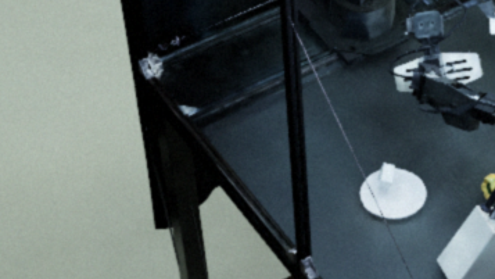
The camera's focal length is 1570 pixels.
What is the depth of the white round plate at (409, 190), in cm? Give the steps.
Real size: about 12.2 cm
Edges: (360, 193), (427, 193)
Apparent size = 427 - 360 = 67 px
Distance = focal length * real size / apparent size = 1570 * 12.2 / 67 = 285.9 cm
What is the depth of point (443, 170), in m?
2.940
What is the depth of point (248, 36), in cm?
319.4
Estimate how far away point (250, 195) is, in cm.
286.9
